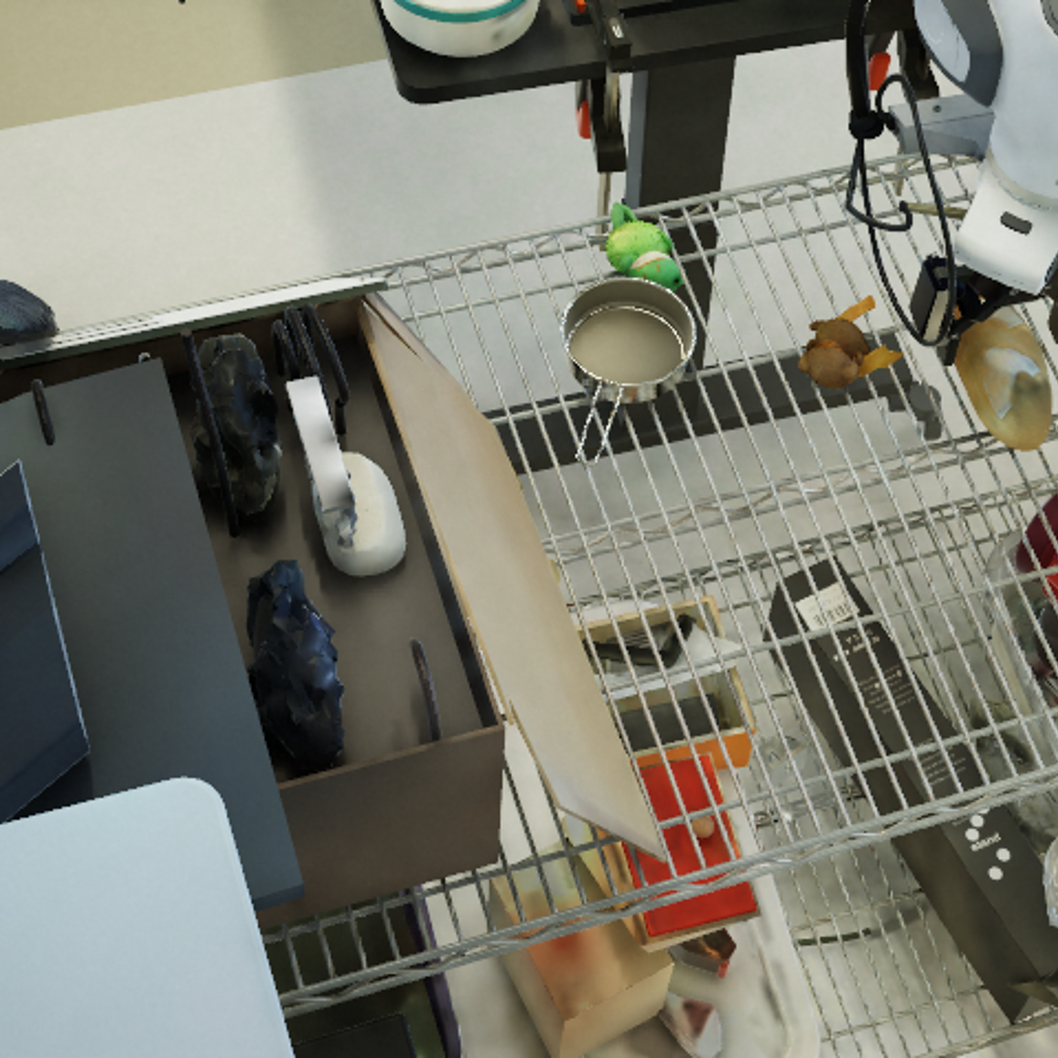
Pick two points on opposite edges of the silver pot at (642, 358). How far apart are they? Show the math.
True size ≈ 8.2 cm
Edge pixels: (573, 375), (687, 360)
Apparent size = √((687 − 573)² + (375 − 360)²) = 115 px
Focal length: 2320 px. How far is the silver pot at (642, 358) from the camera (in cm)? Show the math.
Depth = focal length × true size ÷ apparent size = 2320 × 8.2 ÷ 115 = 165.4 cm
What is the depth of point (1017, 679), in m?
2.206
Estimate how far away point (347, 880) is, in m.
1.408
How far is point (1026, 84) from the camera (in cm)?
141.9
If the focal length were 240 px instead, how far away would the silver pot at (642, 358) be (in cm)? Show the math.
Depth = focal length × true size ÷ apparent size = 240 × 8.2 ÷ 115 = 17.1 cm
